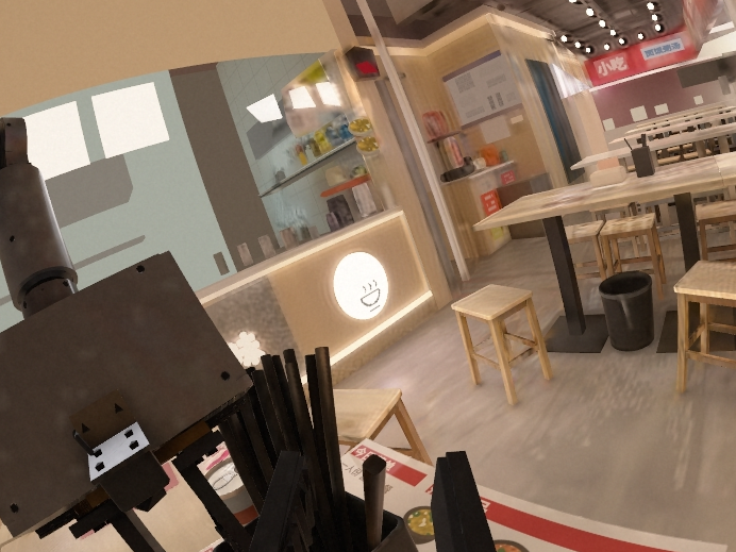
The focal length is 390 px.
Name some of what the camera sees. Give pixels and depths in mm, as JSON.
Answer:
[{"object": "black waste bin", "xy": [623, 329], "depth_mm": 1481}, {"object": "chopstick", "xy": [371, 508], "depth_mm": 126}]

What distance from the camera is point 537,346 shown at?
1580 mm

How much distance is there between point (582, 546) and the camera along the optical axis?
0.21 meters

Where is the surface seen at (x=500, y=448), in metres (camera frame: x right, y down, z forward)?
(0.500, 0.659, 1.330)

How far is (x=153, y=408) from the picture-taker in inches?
5.79

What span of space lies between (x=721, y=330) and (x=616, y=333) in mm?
530

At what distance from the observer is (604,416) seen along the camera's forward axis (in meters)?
1.22

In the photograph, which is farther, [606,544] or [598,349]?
[598,349]

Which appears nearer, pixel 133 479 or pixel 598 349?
pixel 133 479

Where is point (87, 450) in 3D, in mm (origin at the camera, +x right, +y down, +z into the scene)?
(-112, 70, 117)

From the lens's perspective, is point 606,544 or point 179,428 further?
point 606,544

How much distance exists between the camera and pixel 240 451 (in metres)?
0.22

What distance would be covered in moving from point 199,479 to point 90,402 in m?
0.06

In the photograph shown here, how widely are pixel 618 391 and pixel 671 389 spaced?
228mm

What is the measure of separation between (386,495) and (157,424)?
0.29 m

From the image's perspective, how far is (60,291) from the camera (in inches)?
5.96

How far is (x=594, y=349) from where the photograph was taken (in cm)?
165.2

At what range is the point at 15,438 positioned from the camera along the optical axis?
0.353ft
